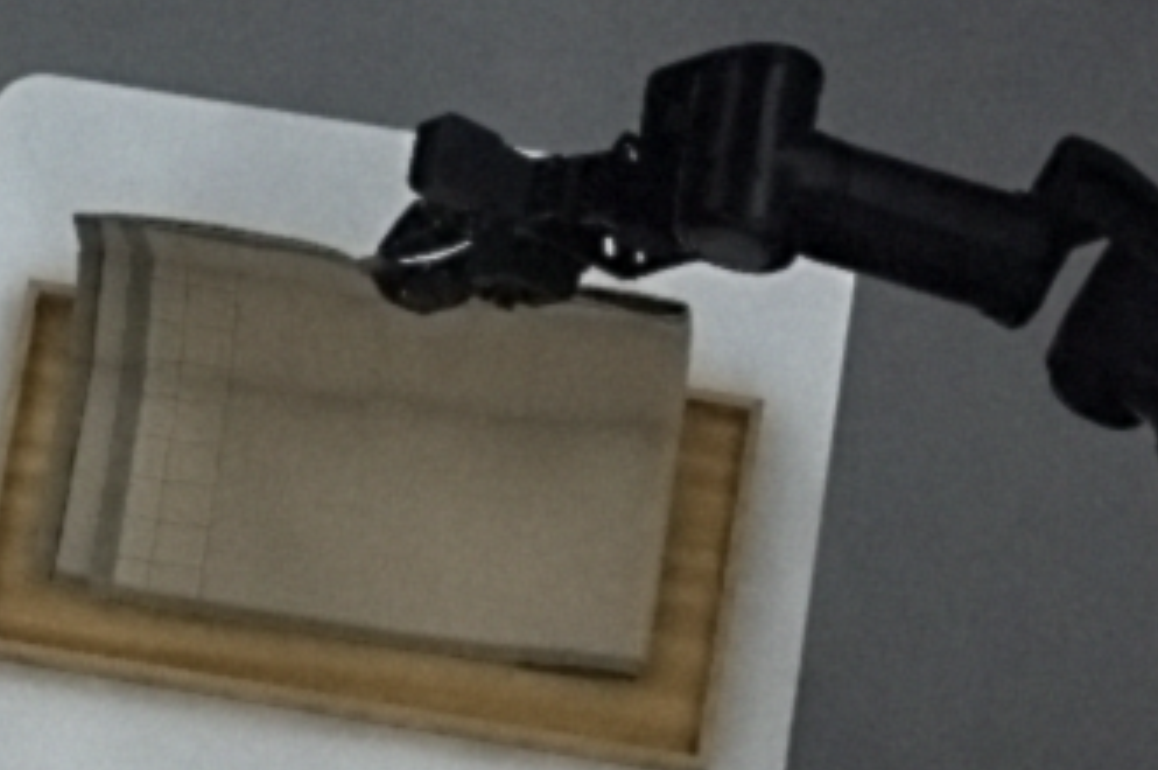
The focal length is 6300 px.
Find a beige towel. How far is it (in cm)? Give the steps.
Location: (411, 435)
Endpoints: (60, 397), (671, 495)
Apparent size = sqrt((671 - 60)^2 + (495 - 397)^2) = 619 px
Physical size: about 41.4 cm
Depth = focal length * physical size / apparent size = 6300 * 41.4 / 619 = 421.4 cm
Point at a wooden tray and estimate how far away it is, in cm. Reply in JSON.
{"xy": [708, 509], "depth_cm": 420.2}
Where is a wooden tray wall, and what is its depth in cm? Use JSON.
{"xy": [162, 680], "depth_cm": 415.1}
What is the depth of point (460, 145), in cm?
384.8
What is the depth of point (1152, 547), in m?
5.023
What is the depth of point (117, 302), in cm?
420.6
